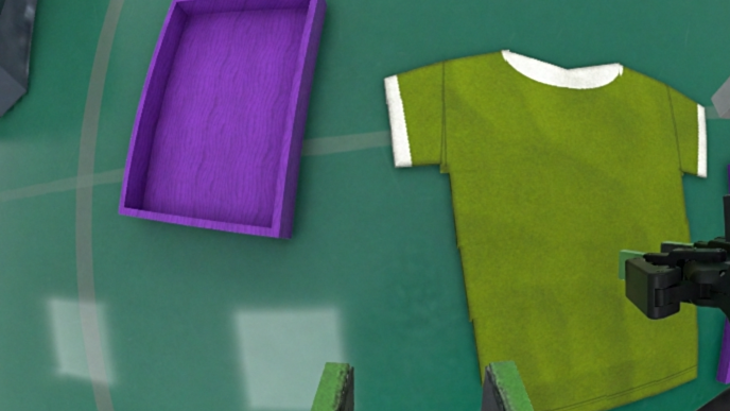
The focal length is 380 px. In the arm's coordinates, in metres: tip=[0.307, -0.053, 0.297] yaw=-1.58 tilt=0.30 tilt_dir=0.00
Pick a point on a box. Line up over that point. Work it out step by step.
Box: at (222, 139)
Where the gripper would land: (411, 292)
Gap right in the picture ≈ -0.209 m
Gap up in the picture ≈ 0.157 m
Picture right, in the arm's axes = (cos(yaw), sin(yaw)) = (cos(-1.58), sin(-1.58)) = (-0.009, -1.000)
Picture up, in the arm's axes = (-sin(yaw), cos(yaw)) = (1.000, -0.009)
Move = gap right × picture right + gap up × picture up = -0.209 × (-0.009, -1.000) + 0.157 × (1.000, -0.009) = (0.159, 0.208) m
Target = tip + move = (0.307, -0.053) + (0.159, 0.208) = (0.466, 0.155) m
Length of the move = √(0.159² + 0.208²) = 0.262 m
Already lined up (within 0.02 m)? 0.262 ≥ 0.02, so no
